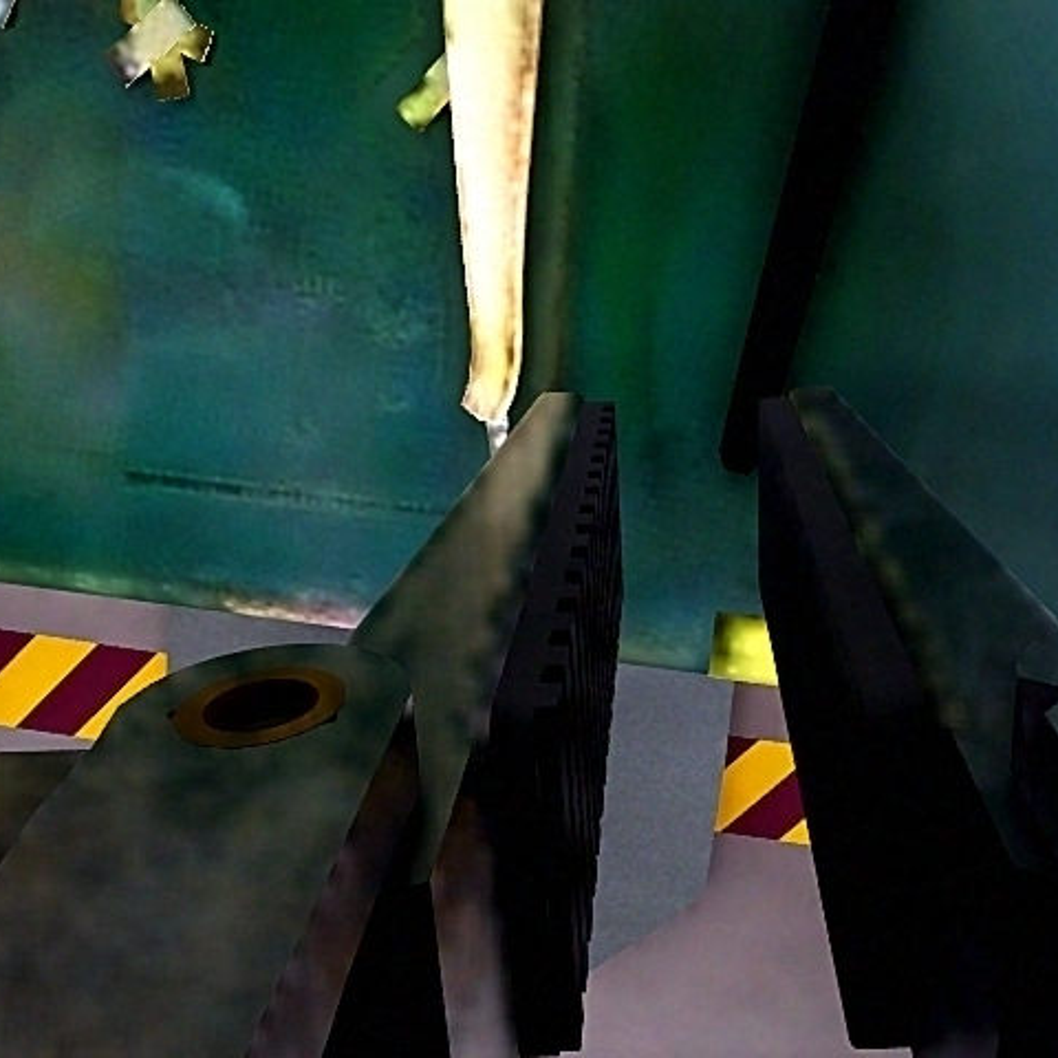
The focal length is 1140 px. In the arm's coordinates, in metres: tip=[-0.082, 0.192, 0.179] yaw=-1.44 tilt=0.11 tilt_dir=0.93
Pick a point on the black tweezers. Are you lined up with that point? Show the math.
Black tweezers: pixel (847, 69)
Where the gripper would land: (723, 381)
Offset right in the image ≈ 0.020 m
Offset up in the image ≈ 0.050 m
Image right, in the arm's axes = (cos(yaw), sin(yaw)) = (cos(-1.44), sin(-1.44)) = (0.130, -0.991)
Image up, in the arm's axes = (-sin(yaw), cos(yaw)) = (0.991, 0.130)
Move = offset right × image right + offset up × image up = 0.020 × (0.130, -0.991) + 0.050 × (0.991, 0.130) = (0.052, -0.013) m
Goal = tip + move = (-0.082, 0.192) + (0.052, -0.013) = (-0.030, 0.179) m
Distance to move = √(0.052² + (-0.013)²) = 0.054 m
Lined up (within 0.02 m)? 0.054 ≥ 0.02, so no
